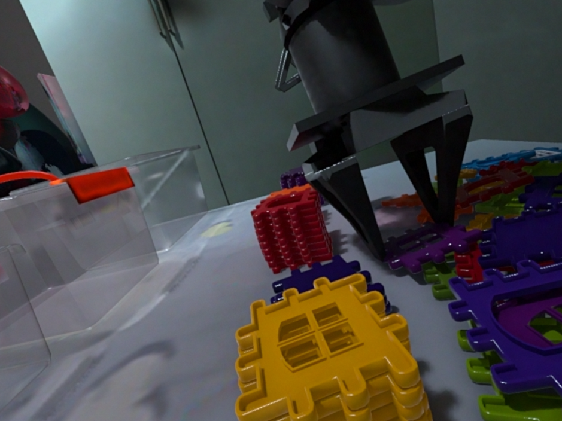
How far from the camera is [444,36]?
0.802m

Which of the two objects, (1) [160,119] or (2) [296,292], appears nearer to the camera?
(2) [296,292]

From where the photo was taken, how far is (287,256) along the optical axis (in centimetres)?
20.5

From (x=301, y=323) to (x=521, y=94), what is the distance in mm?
1146

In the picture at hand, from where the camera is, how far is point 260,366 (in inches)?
3.32

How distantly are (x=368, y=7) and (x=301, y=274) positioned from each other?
0.160m

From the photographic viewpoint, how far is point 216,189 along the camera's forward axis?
3.110 ft

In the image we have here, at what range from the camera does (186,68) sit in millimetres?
842

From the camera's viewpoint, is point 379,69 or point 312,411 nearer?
point 312,411

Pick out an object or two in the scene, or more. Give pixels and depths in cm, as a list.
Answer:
- red toothed block [277,222]: 20.1 cm

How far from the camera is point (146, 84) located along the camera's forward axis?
2.810 ft

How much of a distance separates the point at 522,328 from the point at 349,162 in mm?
99

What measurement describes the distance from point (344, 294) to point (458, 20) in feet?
3.433

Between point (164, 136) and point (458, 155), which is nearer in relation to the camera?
point (458, 155)

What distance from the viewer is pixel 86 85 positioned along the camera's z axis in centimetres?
86.1

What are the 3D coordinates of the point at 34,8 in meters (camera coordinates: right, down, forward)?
(-0.713, -0.585, 0.805)

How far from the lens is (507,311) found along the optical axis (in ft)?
0.344

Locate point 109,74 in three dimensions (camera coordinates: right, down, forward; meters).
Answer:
(-0.527, -0.420, 0.851)
